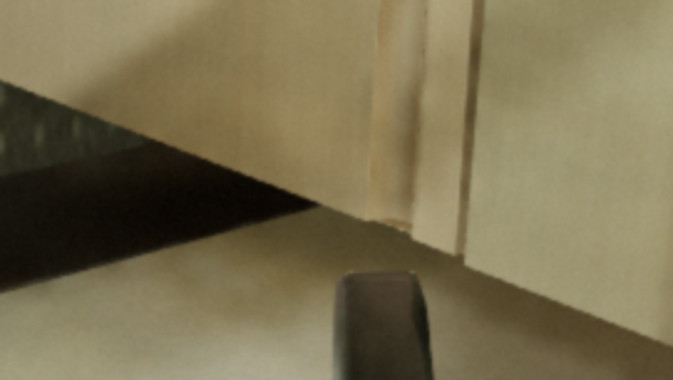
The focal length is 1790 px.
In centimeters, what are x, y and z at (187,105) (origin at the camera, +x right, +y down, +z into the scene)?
(-6.0, -3.4, 71.1)

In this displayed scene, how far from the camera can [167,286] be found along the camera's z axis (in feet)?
2.790

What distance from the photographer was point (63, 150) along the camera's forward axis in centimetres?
98.0

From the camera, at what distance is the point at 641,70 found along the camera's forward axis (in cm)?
54.8

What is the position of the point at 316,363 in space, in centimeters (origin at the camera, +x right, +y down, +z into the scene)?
(-0.9, 7.5, 77.9)

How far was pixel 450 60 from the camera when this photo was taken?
0.604 metres

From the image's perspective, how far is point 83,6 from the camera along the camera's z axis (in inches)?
29.49

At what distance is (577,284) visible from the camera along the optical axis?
58.3 cm

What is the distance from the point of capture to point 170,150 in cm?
101.9

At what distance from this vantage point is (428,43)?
2.002 feet

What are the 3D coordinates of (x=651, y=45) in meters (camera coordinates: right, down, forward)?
(0.096, -0.044, 0.543)

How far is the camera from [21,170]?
963mm
